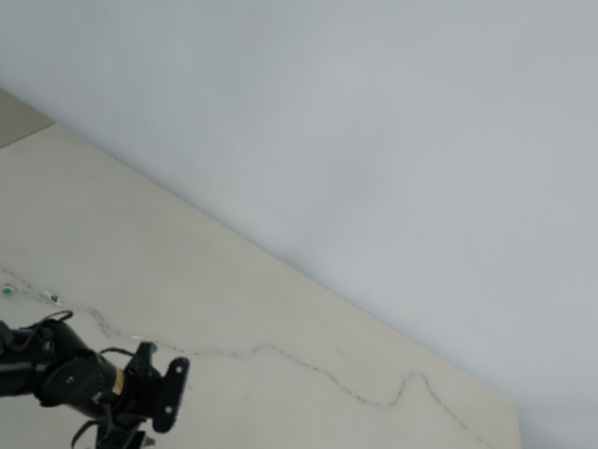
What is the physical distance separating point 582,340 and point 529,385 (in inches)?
7.54

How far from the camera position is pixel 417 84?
598 mm

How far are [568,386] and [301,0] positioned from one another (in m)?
0.972

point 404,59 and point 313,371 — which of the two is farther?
point 313,371

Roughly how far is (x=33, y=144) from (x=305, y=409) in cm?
89.8

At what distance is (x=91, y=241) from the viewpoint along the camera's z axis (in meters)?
0.775

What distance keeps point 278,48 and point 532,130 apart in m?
0.430

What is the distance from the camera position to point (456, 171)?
66.3cm

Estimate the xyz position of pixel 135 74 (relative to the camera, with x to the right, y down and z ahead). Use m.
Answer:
(-0.361, -0.331, 0.769)

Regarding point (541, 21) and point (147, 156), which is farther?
point (147, 156)

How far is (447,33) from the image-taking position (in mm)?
544

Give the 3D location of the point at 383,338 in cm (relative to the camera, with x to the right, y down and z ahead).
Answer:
(20.3, 27.8, 92.6)

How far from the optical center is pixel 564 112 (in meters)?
0.558

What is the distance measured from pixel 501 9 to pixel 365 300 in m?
0.650

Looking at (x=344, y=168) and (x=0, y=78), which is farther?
(x=0, y=78)

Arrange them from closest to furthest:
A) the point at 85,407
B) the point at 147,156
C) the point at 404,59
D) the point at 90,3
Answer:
1. the point at 85,407
2. the point at 404,59
3. the point at 90,3
4. the point at 147,156

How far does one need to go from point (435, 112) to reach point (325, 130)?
194mm

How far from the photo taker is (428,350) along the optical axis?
0.959 metres

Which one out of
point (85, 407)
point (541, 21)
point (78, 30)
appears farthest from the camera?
point (78, 30)

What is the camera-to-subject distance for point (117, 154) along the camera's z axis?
0.940 m

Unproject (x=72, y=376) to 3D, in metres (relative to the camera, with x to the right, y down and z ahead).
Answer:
(-0.218, 0.145, 0.342)

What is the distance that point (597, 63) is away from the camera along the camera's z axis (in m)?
0.512

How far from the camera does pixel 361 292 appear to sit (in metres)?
0.925
